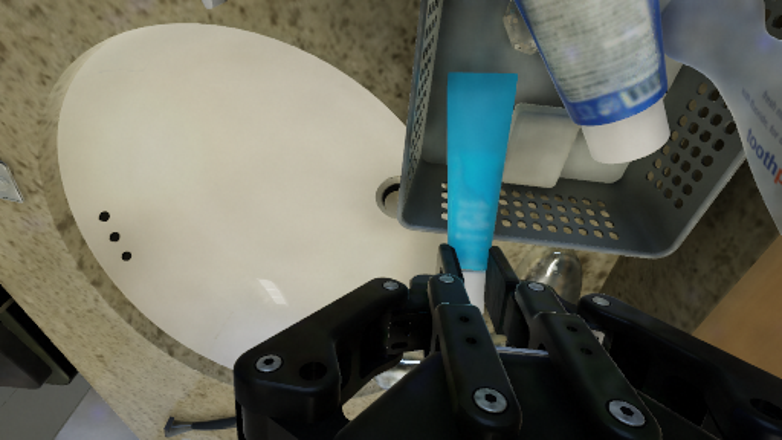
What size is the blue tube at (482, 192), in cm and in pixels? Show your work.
True size ≈ 8.5 cm
Opposite edges: (482, 73), (482, 270)
Size in the image = 270 − 73 = 197 px
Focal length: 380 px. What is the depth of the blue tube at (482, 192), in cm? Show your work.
Distance from the camera = focal length × true size ÷ size in the image = 380 × 8.5 ÷ 197 = 16.4 cm
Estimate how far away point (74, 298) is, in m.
0.380
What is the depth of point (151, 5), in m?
0.205
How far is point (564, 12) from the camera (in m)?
0.163
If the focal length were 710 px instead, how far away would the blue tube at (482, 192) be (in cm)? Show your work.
Distance from the camera = focal length × true size ÷ size in the image = 710 × 8.5 ÷ 197 = 30.6 cm
